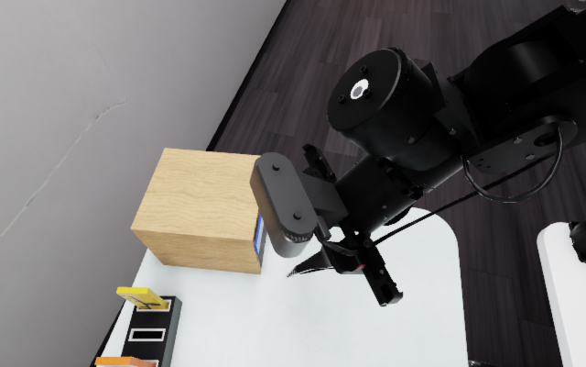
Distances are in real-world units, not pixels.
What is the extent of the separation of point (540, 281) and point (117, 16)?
5.005 feet

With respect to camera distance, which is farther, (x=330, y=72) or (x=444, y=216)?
(x=330, y=72)

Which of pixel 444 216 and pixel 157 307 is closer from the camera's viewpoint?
pixel 157 307

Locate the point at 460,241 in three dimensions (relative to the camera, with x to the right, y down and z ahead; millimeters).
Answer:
(630, 219, 1206)

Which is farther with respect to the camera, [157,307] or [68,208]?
[68,208]

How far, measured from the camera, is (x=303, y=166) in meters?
1.403

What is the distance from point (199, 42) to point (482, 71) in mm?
1125

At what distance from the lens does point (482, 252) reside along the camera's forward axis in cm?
118.1

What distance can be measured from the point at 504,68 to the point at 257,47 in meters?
1.739

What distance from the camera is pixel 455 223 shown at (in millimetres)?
1249

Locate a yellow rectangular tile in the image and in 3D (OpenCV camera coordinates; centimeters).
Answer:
(143, 294), at (-16.5, 12.3, 35.3)

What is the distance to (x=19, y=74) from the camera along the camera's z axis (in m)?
0.568

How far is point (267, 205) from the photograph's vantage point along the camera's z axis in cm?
23.3

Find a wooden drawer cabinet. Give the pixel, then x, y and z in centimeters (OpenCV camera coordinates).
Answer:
(192, 210), at (-12.1, 3.3, 38.5)

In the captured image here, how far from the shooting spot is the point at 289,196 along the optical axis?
0.230 meters

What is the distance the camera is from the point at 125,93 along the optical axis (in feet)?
2.751

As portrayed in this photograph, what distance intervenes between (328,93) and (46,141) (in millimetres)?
1296

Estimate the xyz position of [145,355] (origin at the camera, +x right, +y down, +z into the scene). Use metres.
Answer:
(-0.173, 0.201, 0.374)

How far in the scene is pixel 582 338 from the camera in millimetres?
341
